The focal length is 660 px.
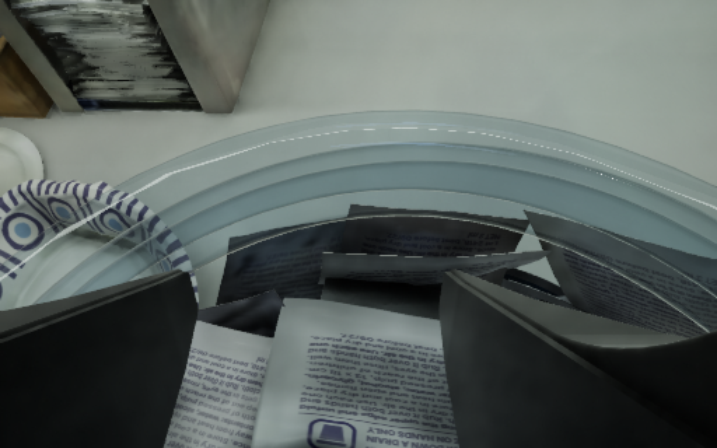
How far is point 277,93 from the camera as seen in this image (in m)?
0.476

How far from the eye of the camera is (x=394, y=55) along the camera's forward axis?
1.562 feet

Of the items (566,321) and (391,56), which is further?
(391,56)

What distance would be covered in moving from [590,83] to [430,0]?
140mm

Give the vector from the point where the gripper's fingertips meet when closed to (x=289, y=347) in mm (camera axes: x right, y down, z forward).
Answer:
(-8, 16, 26)

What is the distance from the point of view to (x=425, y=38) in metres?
0.480

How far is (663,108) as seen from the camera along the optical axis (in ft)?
1.354

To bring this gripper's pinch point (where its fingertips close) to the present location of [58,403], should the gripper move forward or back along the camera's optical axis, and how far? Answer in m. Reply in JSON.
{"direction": "back", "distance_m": 0.053}

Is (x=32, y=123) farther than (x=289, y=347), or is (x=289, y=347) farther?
(x=32, y=123)

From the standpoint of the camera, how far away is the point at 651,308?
157 mm

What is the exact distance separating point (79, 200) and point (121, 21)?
11.6 centimetres

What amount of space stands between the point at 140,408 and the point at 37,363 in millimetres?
33

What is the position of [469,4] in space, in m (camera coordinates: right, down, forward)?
(0.082, -0.162, 0.490)

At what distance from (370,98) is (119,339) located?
15.11 inches

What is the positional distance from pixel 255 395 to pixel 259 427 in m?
0.014

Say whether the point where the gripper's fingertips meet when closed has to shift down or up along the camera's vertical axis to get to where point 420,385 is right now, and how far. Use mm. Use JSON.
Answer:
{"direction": "down", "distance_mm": 25}

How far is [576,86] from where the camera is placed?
0.433 metres

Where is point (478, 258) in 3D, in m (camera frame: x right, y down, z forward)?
(0.030, 0.008, 0.164)

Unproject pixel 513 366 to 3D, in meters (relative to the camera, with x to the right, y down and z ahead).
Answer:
(0.017, 0.016, 0.075)

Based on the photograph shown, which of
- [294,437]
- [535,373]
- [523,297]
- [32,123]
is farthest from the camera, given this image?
[32,123]

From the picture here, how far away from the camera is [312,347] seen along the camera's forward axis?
0.153 meters

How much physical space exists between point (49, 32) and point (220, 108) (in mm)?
121

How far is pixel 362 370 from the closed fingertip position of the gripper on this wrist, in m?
0.033

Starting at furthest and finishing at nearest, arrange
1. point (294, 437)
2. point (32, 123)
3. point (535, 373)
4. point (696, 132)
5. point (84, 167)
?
point (32, 123) > point (84, 167) > point (696, 132) > point (294, 437) > point (535, 373)

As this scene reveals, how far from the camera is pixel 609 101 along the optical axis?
1.385 feet

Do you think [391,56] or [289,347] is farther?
[391,56]

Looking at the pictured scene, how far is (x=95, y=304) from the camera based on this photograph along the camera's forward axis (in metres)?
0.084
